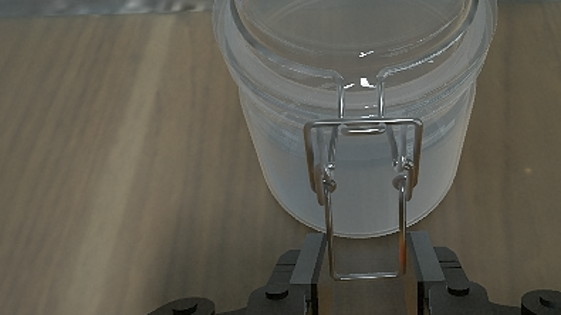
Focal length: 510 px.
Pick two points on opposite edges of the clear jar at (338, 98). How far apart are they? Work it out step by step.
Real span ≈ 7.2 cm
Edges: (238, 96), (472, 103)
Span in the image = √((472 - 238)² + (103 - 96)²) = 234 px
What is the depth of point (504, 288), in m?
0.181
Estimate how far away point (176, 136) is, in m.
0.220
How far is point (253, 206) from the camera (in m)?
0.200
